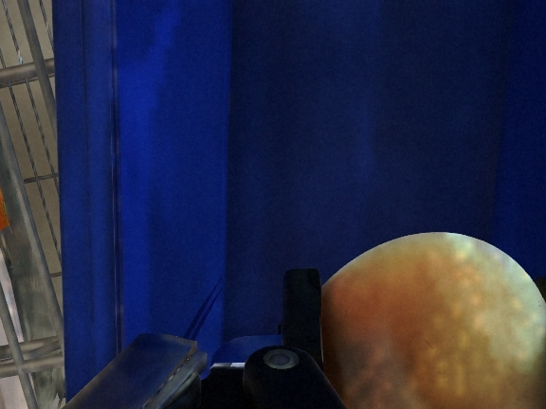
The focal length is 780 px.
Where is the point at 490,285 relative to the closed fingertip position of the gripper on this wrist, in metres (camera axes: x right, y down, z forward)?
(0.006, -0.009, -0.035)

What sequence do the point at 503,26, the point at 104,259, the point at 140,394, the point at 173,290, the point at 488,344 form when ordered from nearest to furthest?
1. the point at 140,394
2. the point at 488,344
3. the point at 104,259
4. the point at 173,290
5. the point at 503,26

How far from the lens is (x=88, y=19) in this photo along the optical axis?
0.480 ft

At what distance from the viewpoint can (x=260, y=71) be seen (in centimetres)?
27.5

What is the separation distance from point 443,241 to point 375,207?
0.139 metres

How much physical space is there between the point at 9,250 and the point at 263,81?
593 millimetres

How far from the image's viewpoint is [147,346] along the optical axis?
0.386ft

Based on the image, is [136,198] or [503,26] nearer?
[136,198]

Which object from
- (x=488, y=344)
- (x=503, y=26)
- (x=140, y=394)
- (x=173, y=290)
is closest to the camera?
(x=140, y=394)

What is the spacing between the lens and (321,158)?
281mm

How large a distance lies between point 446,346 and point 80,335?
75 millimetres

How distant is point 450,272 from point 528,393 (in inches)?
1.05

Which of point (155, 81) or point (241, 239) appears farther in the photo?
point (241, 239)

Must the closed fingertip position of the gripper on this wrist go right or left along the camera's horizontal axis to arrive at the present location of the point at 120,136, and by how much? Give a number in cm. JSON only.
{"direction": "left", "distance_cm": 6.3}

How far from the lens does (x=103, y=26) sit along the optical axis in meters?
0.146

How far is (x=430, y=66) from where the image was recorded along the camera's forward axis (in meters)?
0.273

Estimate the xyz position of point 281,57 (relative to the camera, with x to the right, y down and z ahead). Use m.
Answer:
(0.003, -0.051, 0.274)

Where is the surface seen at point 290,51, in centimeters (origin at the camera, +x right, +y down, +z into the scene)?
(0.6, -5.3, 27.3)

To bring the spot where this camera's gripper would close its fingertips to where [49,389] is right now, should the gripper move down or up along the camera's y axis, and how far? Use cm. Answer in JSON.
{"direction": "down", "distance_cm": 18.0}

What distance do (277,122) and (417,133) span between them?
5.0cm

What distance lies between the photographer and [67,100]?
15.0 centimetres

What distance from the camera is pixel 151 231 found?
190 millimetres

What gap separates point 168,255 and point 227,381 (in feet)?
0.281

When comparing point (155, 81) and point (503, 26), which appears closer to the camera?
point (155, 81)

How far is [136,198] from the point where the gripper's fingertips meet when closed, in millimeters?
67

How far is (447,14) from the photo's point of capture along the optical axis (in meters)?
0.269

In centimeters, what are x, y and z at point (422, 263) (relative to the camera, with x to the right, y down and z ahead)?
(2.6, 1.0, 13.9)
